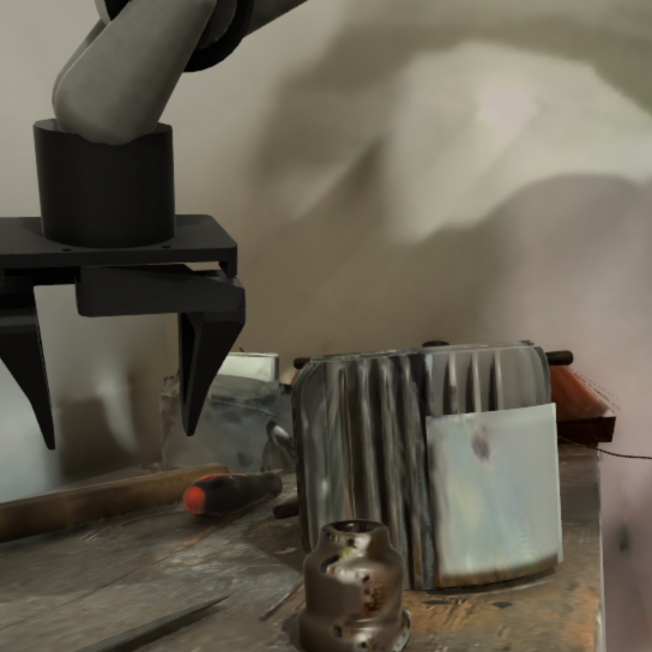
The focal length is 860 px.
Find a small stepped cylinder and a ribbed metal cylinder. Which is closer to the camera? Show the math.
Small stepped cylinder: at (339, 604), depth ≈ 34.4 cm
Ribbed metal cylinder: at (414, 436), depth ≈ 43.5 cm
Comparison: 34.4 < 43.5
Answer: small stepped cylinder
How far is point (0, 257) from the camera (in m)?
0.338
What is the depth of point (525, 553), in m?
0.442
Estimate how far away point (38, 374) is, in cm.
37.0
